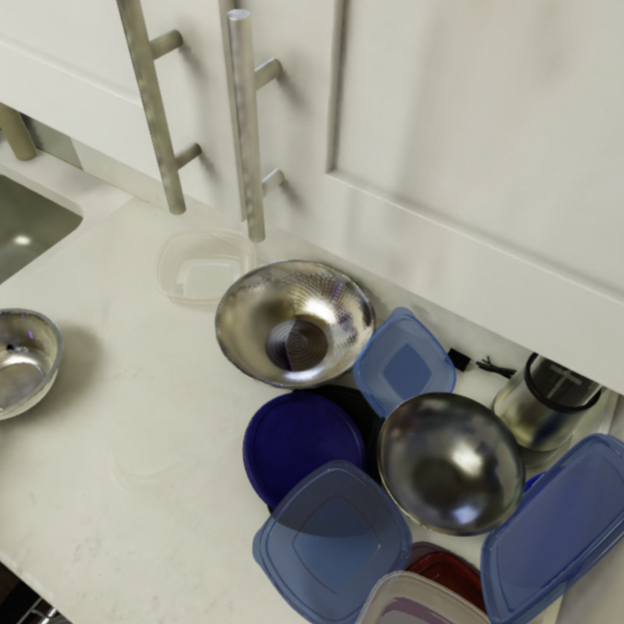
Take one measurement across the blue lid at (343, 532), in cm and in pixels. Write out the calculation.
Real size ≈ 18.0 cm
Opposite edges: (284, 600), (382, 489)
Size in pixels = √((382 - 284)² + (600 - 489)²) = 148 px
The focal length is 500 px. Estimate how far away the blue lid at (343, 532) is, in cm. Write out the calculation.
Distance from the camera = focal length · real size / size in pixels = 500 · 18.0 / 148 = 60.8 cm
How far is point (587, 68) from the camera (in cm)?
21.6
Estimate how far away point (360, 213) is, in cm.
33.6
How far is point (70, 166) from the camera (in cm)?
116.1
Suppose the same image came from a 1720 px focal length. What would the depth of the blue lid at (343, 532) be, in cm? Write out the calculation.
Distance from the camera = focal length · real size / size in pixels = 1720 · 18.0 / 148 = 209.2 cm
